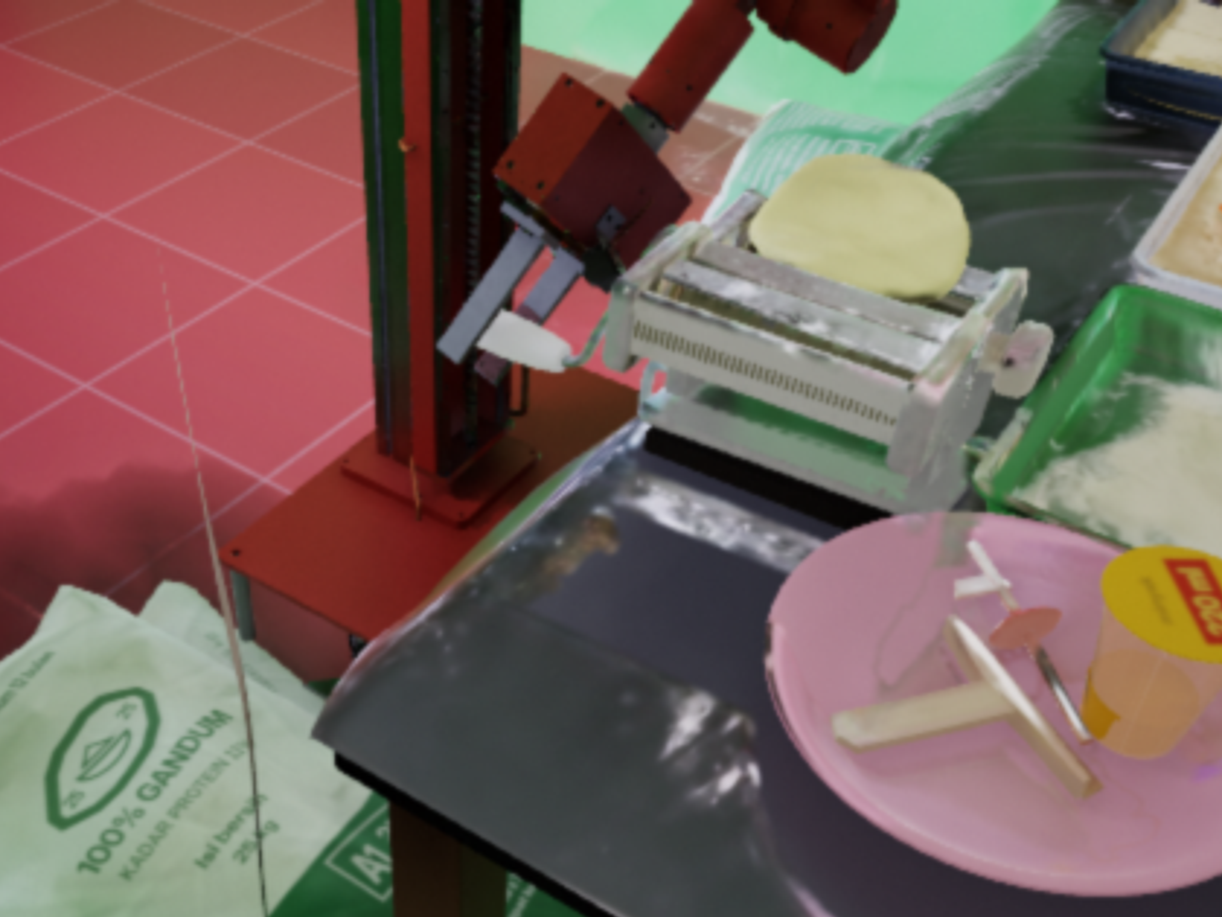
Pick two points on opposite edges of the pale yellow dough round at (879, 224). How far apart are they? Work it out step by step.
Real size ≈ 11.2 cm
Opposite edges: (776, 192), (968, 253)
Size in the image = sqrt((968 - 776)^2 + (253 - 192)^2) = 201 px
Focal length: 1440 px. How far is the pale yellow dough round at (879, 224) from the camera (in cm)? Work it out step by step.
Depth = focal length * real size / size in the image = 1440 * 11.2 / 201 = 80.2 cm
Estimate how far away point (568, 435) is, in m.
1.81
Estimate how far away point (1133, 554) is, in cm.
65.2
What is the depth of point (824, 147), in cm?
254.5
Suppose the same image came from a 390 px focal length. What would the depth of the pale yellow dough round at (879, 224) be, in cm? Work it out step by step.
Depth = focal length * real size / size in the image = 390 * 11.2 / 201 = 21.7 cm
